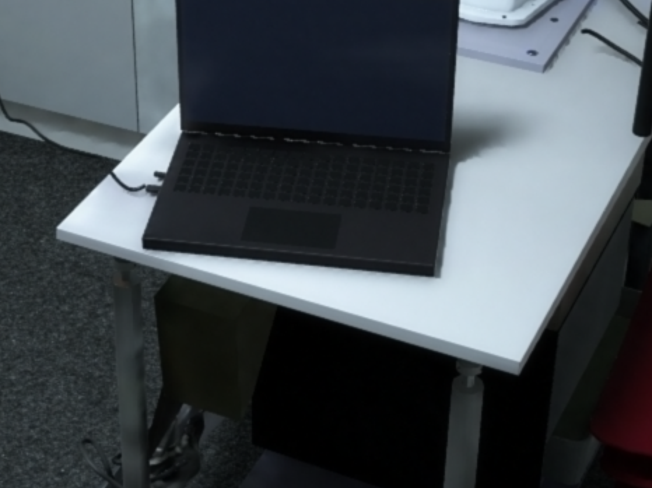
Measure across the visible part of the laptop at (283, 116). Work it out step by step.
Physical span ≈ 35.4 cm
Endpoints: (179, 107), (451, 133)
Span in the image = √((451 - 179)² + (133 - 107)²) = 273 px
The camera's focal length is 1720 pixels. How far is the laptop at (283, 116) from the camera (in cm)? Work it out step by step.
Distance from the camera = focal length · physical span / span in the image = 1720 · 35.4 / 273 = 223.0 cm
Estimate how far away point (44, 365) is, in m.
3.092
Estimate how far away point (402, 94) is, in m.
2.175
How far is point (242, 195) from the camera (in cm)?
215.6
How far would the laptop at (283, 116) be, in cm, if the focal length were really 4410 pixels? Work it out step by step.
Distance from the camera = focal length · physical span / span in the image = 4410 · 35.4 / 273 = 571.8 cm
